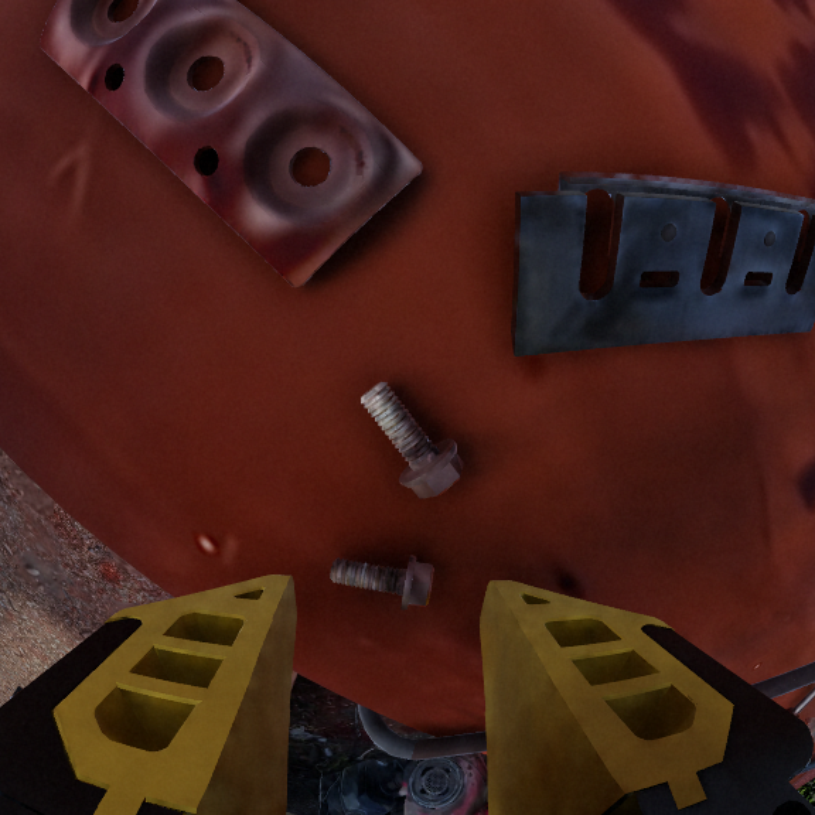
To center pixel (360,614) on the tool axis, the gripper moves 0.8 centimetres left and 1.8 centimetres down.
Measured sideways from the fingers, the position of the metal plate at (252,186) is 2.2 centimetres left.
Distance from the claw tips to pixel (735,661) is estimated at 16.7 centimetres.
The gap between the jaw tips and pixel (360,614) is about 2.2 centimetres.
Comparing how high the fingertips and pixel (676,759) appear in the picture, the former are higher.
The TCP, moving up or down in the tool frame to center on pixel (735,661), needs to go 8.1 centimetres down.
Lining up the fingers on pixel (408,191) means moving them 0.3 centimetres right and 7.6 centimetres up.
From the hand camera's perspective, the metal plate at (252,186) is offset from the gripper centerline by 7.8 centimetres up.
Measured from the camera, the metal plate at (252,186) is 6.4 centimetres away.
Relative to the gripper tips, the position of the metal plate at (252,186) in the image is higher.
